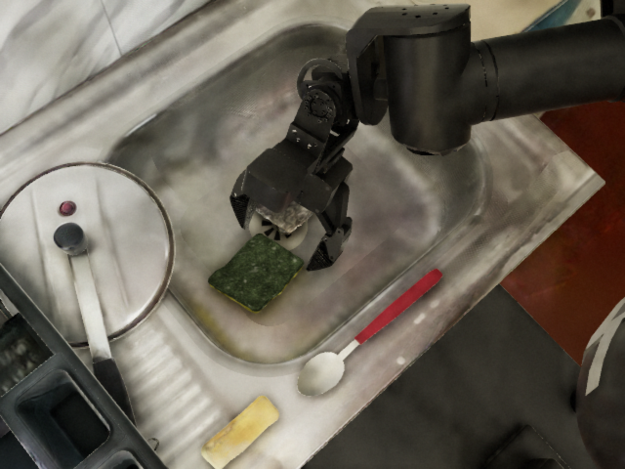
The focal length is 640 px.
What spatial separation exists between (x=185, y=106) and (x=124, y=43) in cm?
9.9

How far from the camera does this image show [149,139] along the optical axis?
0.783 m

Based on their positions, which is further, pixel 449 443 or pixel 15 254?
pixel 449 443

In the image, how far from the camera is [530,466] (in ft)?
3.610

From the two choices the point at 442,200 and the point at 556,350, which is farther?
the point at 556,350

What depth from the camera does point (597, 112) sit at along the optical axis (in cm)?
177.2

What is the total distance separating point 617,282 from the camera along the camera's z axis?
1.602 meters

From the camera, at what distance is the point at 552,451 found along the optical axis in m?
1.139

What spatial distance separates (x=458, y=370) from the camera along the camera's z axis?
3.960ft

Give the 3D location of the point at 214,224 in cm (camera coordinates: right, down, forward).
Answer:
(-13.3, -1.4, 86.2)

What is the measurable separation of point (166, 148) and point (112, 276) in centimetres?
21.6

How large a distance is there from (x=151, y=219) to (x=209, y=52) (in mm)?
234

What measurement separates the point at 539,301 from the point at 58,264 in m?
1.232

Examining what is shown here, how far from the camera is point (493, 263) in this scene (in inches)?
28.10

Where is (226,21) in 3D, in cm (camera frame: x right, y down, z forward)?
(-10.9, -26.9, 80.6)

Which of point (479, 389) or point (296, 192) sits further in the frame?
point (479, 389)

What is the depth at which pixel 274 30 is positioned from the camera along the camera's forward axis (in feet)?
2.665
